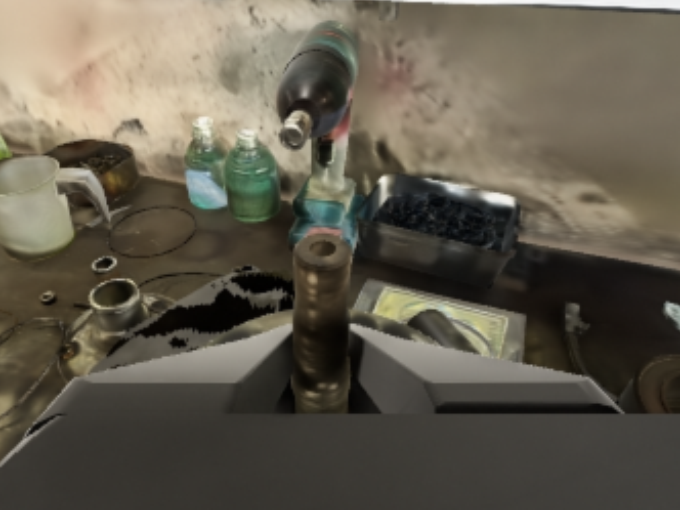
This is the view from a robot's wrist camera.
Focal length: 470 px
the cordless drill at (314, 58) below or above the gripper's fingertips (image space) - Above.
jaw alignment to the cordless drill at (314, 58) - Left: 1 mm / up: 94 mm.
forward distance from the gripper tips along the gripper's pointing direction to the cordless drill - 277 mm.
